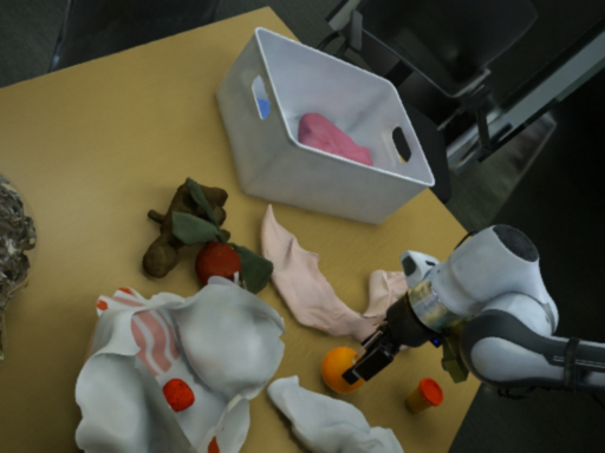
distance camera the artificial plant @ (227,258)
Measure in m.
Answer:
1.22m
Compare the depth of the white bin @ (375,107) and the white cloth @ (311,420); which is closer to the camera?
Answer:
the white cloth
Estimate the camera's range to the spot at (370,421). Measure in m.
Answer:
1.32m
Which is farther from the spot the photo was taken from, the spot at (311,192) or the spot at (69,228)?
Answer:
the spot at (311,192)
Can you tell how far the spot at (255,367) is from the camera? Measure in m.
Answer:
1.10m
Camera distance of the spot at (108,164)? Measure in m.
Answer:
1.28m
